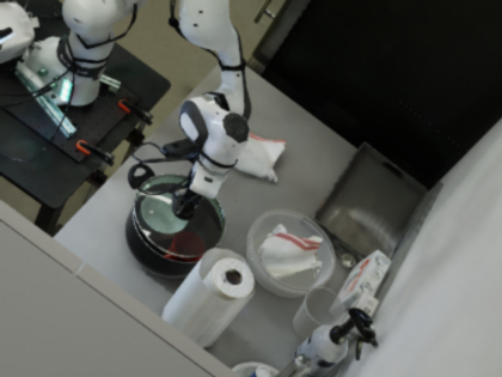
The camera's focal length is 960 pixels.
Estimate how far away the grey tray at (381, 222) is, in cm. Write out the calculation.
Actual size ≈ 26.5 cm
Edges: (334, 184), (406, 232)
Size in the image = √((406 − 334)² + (232 − 184)²) = 87 px
Depth = focal length × actual size ÷ size in the image = 960 × 26.5 ÷ 87 = 292.4 cm
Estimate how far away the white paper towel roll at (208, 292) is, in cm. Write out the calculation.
Actual size ≈ 15.0 cm
Edges: (187, 276), (236, 314)
Size in the image = √((236 − 187)² + (314 − 276)²) = 62 px
Depth = focal length × actual size ÷ size in the image = 960 × 15.0 ÷ 62 = 232.3 cm
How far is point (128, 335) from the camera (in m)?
0.871
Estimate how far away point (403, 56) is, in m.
2.895
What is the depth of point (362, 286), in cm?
259.8
